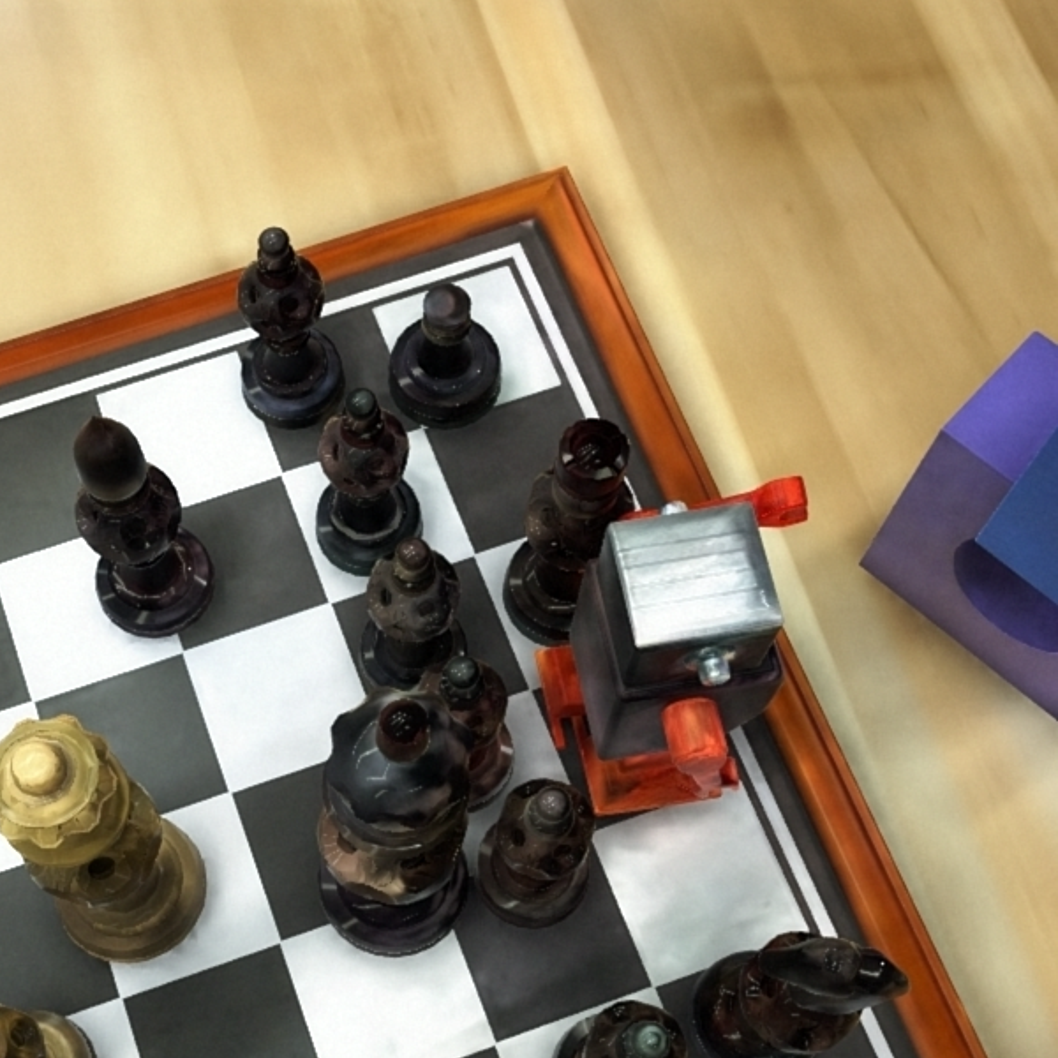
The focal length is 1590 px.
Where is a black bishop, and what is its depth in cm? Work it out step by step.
Location: (141, 579)
Edge pixels: (90, 546), (181, 503)
Apparent size = sqrt((181 - 90)^2 + (546 - 503)^2) = 101 px
Physical size: about 2.3 cm
Depth = focal length * physical size / apparent size = 1590 * 2.3 / 101 = 36.2 cm
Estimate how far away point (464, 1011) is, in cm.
37.3
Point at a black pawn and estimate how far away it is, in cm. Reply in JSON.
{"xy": [348, 514], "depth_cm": 40.0}
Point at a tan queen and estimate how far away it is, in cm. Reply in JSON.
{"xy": [46, 782], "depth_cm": 28.5}
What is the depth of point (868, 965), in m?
0.292
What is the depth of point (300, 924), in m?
0.381
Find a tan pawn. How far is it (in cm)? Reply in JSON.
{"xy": [9, 1057], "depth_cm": 32.1}
